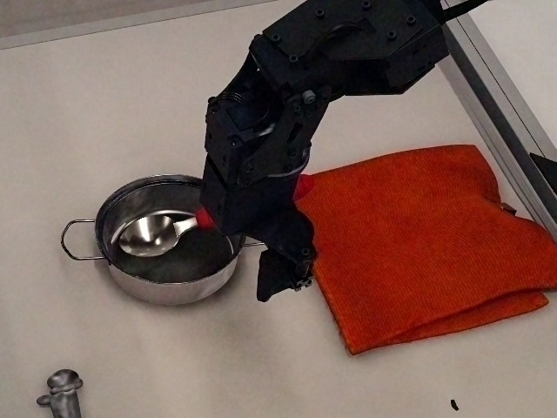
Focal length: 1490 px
<question>Quick one: depth of the orange cloth @ (x=433, y=221)? Tell me briefly.</question>
<answer>1.021 meters from the camera.</answer>
<question>At what distance from the camera does the red handled utensil @ (x=163, y=233) appear? Answer in a sentence.</question>
<answer>The red handled utensil @ (x=163, y=233) sits about 1.003 meters away.</answer>
<question>From where this photo was taken, how far away is the surface at (x=90, y=43)? Answer in a sentence.</question>
<answer>The depth is 1.160 meters.</answer>
<question>I'd like the distance from the camera to the grey knife @ (x=66, y=387). Answer in a sentence.</question>
<answer>I'd say 0.923 meters.</answer>
<question>How far away does the surface at (x=44, y=136) sit from the point where this was shot? Answer in a sentence.</question>
<answer>It's about 1.086 meters away.</answer>
<question>Estimate how far the red handled utensil @ (x=163, y=233) lies from the grey knife @ (x=66, y=387) in the physical scene. Tell me briefly.</question>
<answer>Approximately 0.134 meters.</answer>
